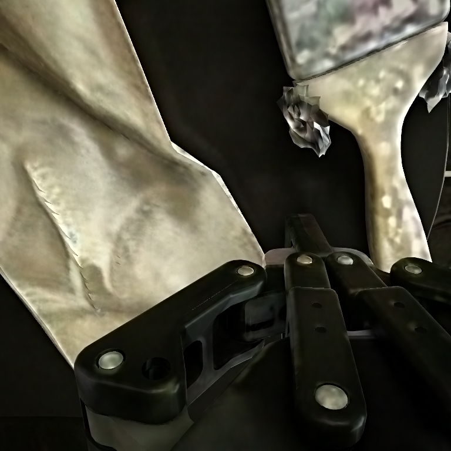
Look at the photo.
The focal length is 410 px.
Figure out the three-component gripper-frame offset to the spot at <184, 7>. In cm, please. No need to be exact. Digits only. Count right and down and forward as positive. Answer: -4, -8, 1
In the wrist-mounted camera's frame, is an up or a down shift needed to point at the spot at <22, 324>? Answer: down
For the next grasp on the spot at <197, 11>, shift left or shift right? Answer: left
Find the gripper-frame vertical offset from the pointing axis to the spot at <197, 11>. In cm, please. No need to be exact. Digits only. Use signs: + is down. Answer: -8
